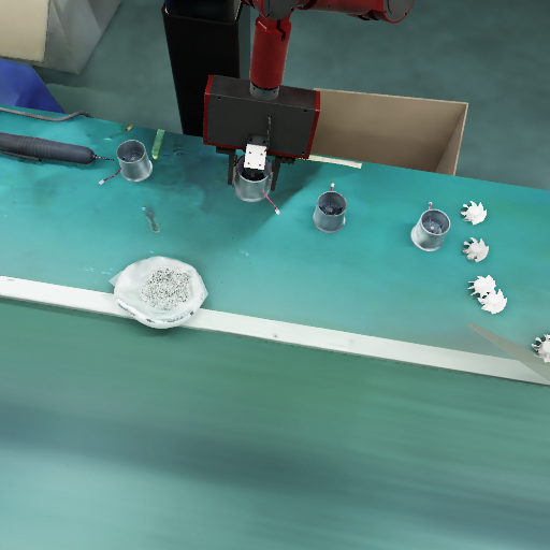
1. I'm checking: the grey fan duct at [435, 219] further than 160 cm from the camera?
No
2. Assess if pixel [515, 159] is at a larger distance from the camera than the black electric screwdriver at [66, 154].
Yes
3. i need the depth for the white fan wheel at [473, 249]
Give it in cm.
99.8
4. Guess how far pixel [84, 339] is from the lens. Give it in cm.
92.7
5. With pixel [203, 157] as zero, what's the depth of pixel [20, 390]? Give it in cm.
-20.0
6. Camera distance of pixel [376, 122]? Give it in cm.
156.3
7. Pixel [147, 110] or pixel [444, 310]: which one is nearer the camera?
pixel [444, 310]
